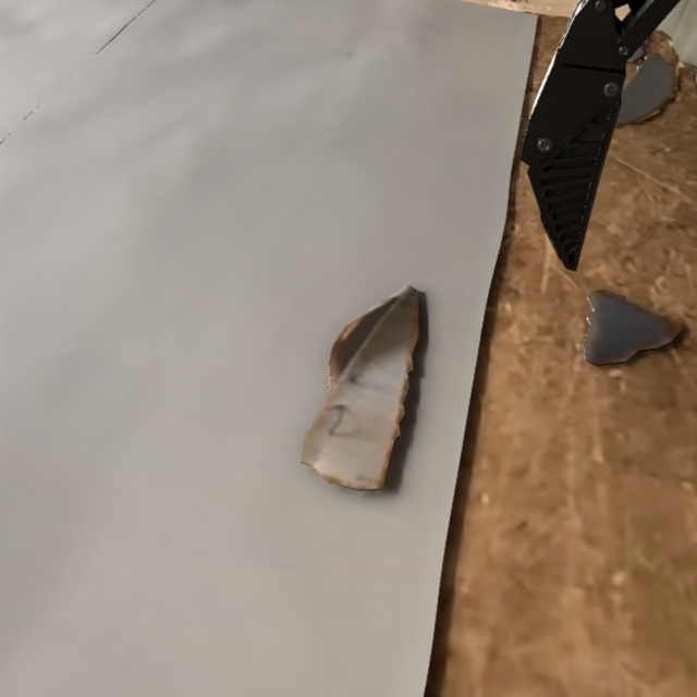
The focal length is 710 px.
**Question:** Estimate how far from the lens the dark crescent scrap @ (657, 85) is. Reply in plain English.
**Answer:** From the viewpoint of this photo, the dark crescent scrap @ (657, 85) is 18.8 inches away.

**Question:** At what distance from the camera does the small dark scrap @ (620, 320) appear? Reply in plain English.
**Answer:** The small dark scrap @ (620, 320) appears at a camera distance of 12.7 inches.

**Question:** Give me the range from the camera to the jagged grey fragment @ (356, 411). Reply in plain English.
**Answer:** The range from the camera to the jagged grey fragment @ (356, 411) is 11.2 inches.

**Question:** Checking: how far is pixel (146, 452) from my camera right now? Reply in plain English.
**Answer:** The z-distance from the camera to pixel (146, 452) is 10.8 inches.

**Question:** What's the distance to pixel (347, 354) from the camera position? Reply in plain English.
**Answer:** From the viewpoint of this photo, pixel (347, 354) is 12.0 inches away.

